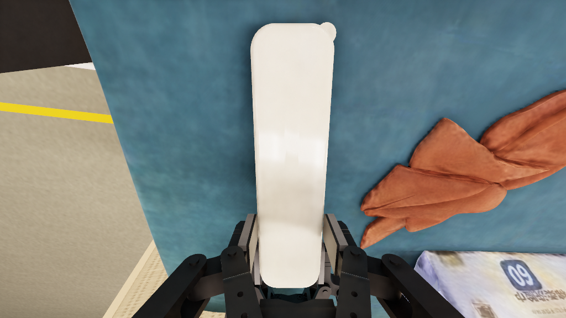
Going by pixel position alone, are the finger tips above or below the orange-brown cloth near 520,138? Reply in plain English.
The finger tips appear below the orange-brown cloth near 520,138 in the frame.
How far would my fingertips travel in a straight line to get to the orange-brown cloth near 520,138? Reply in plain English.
The orange-brown cloth near 520,138 is 20.3 centimeters away.
